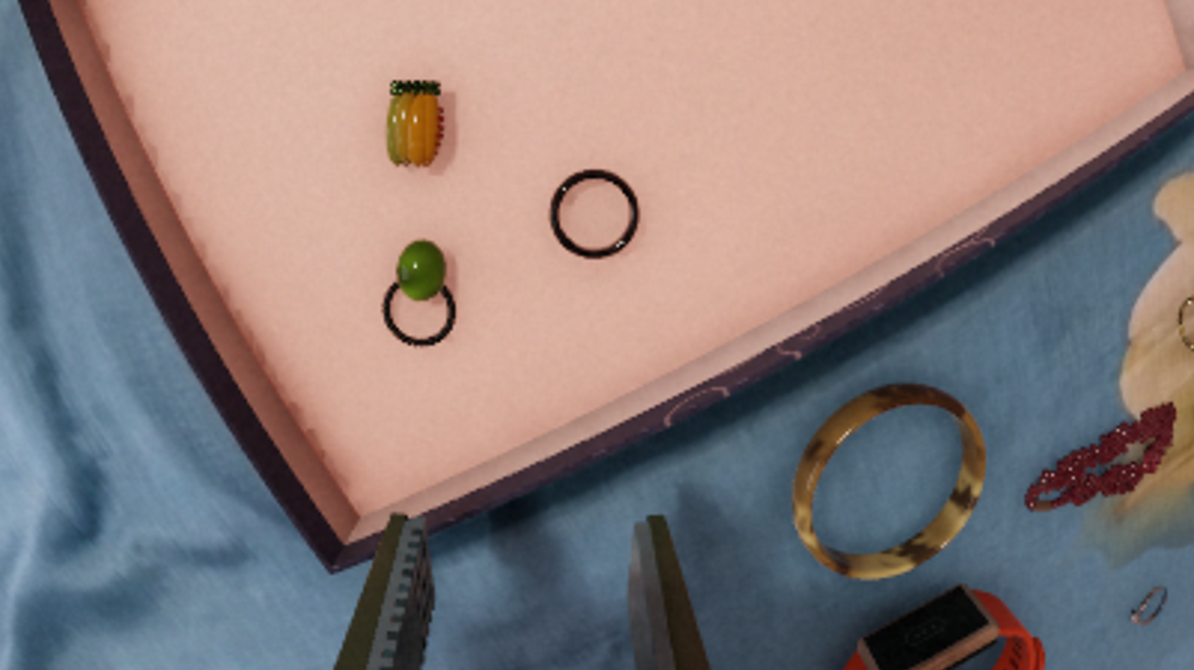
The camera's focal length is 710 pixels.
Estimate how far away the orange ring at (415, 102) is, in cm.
16.8
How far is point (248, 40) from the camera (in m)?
0.165
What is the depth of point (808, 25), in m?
0.162
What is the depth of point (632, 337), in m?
0.179
